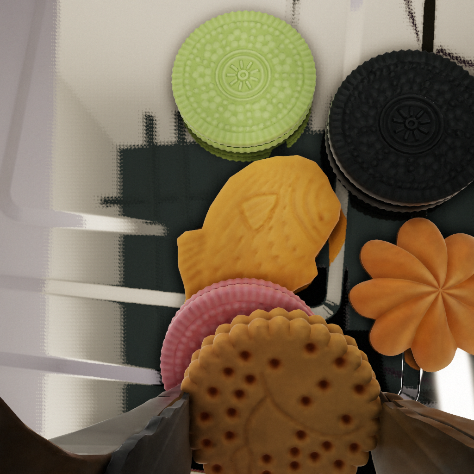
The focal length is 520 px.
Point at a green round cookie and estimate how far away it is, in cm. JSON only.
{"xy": [260, 85], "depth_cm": 15.8}
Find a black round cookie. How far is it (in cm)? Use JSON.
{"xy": [383, 132], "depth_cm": 14.9}
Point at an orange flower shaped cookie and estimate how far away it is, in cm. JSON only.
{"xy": [407, 284], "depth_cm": 13.9}
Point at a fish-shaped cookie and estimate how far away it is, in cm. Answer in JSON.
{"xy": [283, 218], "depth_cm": 13.8}
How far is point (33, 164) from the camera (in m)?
0.167
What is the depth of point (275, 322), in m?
0.116
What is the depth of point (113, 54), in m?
0.172
